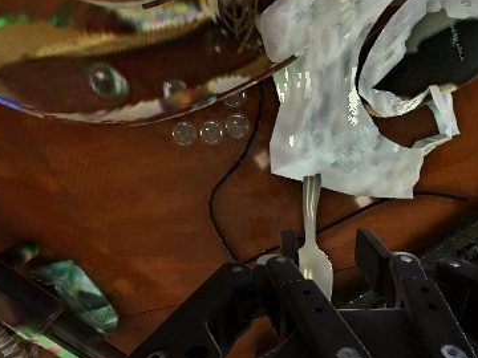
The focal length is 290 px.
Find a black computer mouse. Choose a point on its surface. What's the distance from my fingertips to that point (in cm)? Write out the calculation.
Where the fingertips would meet: pixel (325, 244), depth ≈ 17.1 cm
Black computer mouse: pixel (442, 45), depth ≈ 17.2 cm
Ahead = object depth - fingertip depth = 17.2 - 17.1 = 0.1 cm
Right of the fingertips ≈ 7.0 cm
Down from the fingertips ≈ -11.8 cm
Straight-line distance = √(ahead² + right² + down²) = √(0.1² + 7.0² + (-11.8)²) = 13.7 cm
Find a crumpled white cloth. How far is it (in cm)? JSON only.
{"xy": [316, 90], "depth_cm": 18.4}
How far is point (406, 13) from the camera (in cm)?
16.1
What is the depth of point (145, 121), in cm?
16.8
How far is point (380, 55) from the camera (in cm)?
17.0
